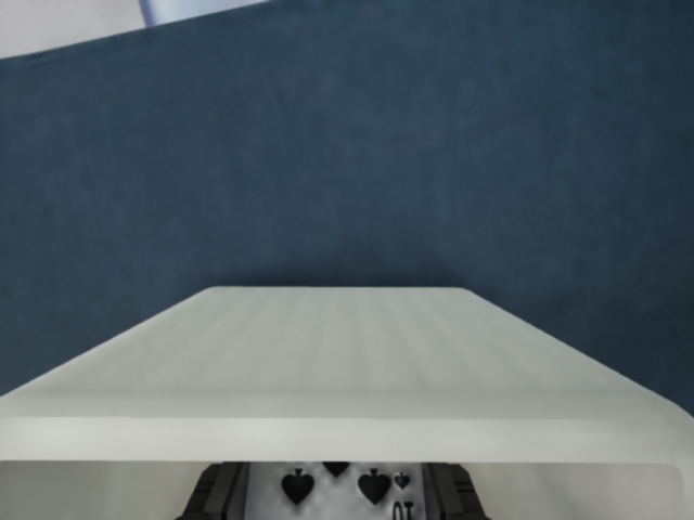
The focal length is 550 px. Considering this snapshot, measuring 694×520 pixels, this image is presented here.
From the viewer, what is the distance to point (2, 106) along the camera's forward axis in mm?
253

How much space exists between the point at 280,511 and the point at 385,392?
3.68 inches

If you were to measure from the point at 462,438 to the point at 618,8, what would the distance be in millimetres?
231

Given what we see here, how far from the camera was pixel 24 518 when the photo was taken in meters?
0.123

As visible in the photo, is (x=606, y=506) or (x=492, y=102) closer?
(x=606, y=506)

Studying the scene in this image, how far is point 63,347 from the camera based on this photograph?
0.894ft

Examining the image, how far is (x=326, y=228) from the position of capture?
262mm

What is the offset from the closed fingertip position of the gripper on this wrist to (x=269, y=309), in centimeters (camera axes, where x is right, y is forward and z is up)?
(-2.4, 1.0, 5.5)

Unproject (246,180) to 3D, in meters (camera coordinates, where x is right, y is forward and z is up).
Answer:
(-0.047, 0.259, 0.038)

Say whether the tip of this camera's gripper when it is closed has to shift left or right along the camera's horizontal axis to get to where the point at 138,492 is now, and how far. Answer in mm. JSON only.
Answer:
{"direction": "left", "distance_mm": 69}

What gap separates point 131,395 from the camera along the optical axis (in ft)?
0.334

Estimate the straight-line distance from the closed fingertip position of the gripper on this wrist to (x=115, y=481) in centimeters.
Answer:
7.0

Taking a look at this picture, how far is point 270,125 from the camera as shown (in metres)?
0.254

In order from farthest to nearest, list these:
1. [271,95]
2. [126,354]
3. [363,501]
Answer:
[271,95] → [363,501] → [126,354]

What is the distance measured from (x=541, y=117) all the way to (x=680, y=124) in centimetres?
6.5

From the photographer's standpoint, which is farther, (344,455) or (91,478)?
(91,478)

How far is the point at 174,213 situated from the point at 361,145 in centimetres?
9.5

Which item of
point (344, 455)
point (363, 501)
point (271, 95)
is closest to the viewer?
point (344, 455)

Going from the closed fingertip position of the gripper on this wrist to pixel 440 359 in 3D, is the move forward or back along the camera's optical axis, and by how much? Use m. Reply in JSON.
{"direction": "back", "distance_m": 0.056}

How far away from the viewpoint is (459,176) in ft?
0.847

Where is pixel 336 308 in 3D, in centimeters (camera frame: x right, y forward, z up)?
(-0.4, 19.6, -1.7)

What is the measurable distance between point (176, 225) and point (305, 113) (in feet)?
0.267

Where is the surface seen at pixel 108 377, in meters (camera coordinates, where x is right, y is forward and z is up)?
(-0.049, 0.112, -0.024)

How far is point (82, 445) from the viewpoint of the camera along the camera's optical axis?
96 mm

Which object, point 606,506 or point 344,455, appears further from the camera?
point 606,506

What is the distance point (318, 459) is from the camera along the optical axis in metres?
0.096

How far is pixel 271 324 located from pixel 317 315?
0.065 feet
